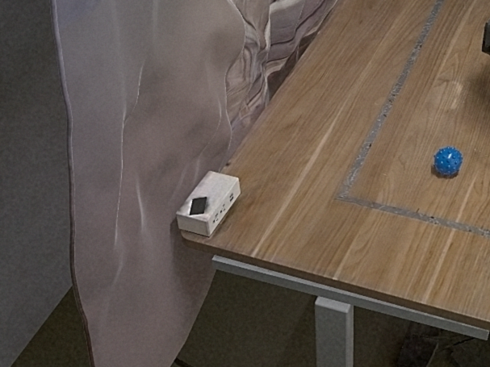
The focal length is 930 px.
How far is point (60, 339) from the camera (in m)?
2.777
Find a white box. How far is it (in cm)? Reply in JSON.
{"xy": [213, 190], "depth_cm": 188.6}
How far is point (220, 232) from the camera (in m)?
1.860
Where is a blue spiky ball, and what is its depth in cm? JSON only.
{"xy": [450, 161], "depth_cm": 193.9}
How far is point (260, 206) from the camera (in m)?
1.915
